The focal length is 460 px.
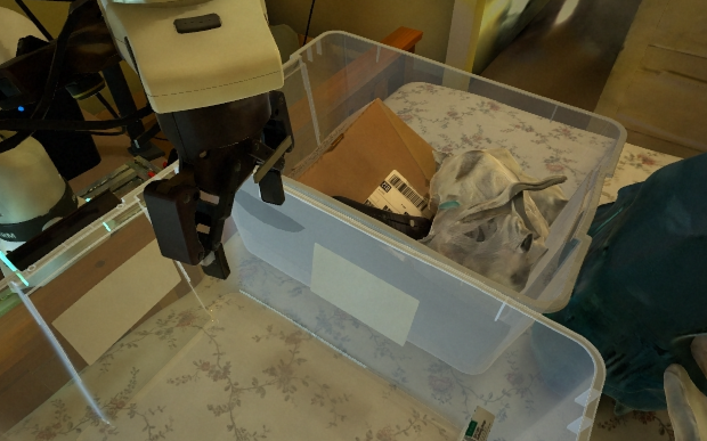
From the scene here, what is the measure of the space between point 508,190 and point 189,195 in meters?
0.45

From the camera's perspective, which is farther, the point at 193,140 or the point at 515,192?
the point at 515,192

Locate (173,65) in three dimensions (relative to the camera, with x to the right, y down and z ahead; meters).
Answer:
(-0.080, -0.069, 0.204)

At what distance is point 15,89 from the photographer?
0.854ft

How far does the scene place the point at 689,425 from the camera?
16.56 inches

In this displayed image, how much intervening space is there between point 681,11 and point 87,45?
2069 mm

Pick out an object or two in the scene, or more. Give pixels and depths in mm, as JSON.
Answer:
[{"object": "small white carton", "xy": [485, 418], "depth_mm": 547}]

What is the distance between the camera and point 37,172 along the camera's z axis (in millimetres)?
634

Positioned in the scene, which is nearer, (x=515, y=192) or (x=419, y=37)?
(x=515, y=192)

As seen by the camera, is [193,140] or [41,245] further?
[41,245]

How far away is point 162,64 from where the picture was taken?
0.20 metres

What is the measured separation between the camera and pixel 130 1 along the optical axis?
22.2 centimetres

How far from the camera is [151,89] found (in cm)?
20.2

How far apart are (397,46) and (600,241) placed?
28.79 inches

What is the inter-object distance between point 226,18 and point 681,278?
0.48 m

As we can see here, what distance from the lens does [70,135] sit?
956 mm

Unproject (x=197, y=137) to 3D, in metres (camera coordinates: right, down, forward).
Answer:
(-0.096, -0.051, 0.282)

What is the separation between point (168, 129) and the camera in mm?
286
